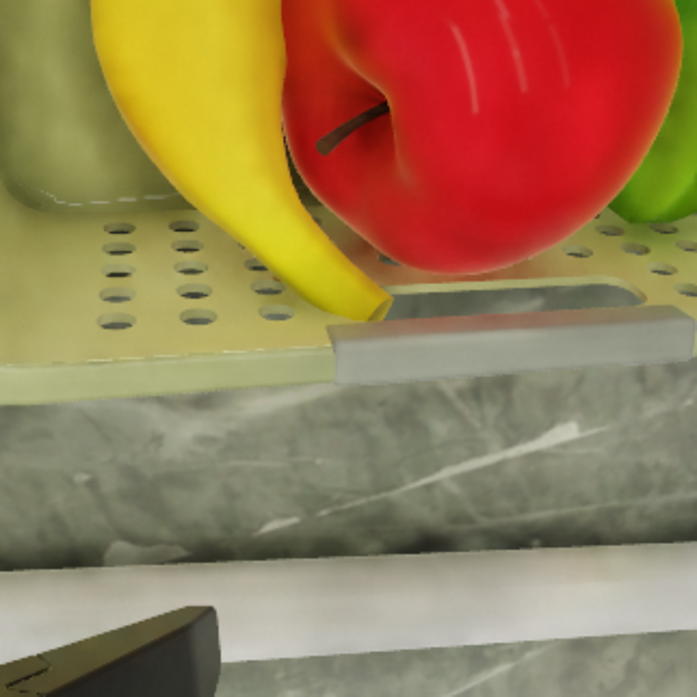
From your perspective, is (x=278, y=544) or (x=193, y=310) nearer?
(x=193, y=310)

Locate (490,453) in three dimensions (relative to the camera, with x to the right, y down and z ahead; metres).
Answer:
(0.039, 0.029, 0.319)

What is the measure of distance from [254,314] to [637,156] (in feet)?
0.261

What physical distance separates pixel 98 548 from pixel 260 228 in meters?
0.118

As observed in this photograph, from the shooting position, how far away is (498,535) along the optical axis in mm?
329

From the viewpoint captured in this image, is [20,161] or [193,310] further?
[20,161]

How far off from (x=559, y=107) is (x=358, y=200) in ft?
0.163

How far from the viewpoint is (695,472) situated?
1.104 feet

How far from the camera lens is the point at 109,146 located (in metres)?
0.268

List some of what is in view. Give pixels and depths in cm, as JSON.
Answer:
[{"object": "red fruit", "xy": [436, 27], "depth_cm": 20.3}]

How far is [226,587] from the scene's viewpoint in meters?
0.287

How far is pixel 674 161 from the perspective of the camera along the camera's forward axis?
0.838ft

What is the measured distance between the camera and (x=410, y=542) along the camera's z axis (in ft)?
1.058

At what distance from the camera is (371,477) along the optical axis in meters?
0.313

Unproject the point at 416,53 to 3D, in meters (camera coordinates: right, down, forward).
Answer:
(0.012, -0.050, 0.205)

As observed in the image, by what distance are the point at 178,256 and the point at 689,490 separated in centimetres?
17.4

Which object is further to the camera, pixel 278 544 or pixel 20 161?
pixel 278 544

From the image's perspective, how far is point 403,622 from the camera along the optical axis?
0.968 ft
